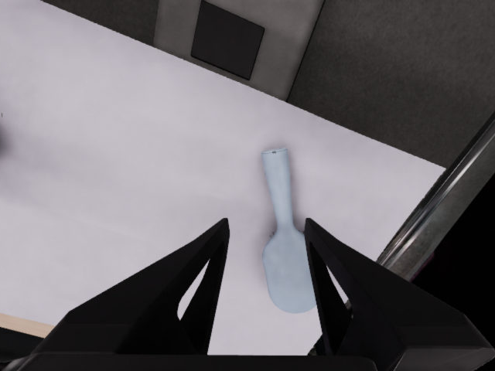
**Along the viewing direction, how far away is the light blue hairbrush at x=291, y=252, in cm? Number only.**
20.9

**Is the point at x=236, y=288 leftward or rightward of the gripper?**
left

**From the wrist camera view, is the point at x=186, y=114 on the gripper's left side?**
yes

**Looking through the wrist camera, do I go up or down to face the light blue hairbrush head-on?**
down

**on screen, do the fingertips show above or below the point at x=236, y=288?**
above

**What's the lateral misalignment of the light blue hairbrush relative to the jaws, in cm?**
right 3.0

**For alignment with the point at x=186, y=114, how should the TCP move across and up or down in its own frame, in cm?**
left 9.5, up 5.4

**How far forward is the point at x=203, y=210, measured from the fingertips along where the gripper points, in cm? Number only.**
10.4

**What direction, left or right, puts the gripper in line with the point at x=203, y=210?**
left

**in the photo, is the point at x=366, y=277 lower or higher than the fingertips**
lower

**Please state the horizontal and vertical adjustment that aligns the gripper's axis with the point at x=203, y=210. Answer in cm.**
left 8.8, down 6.8

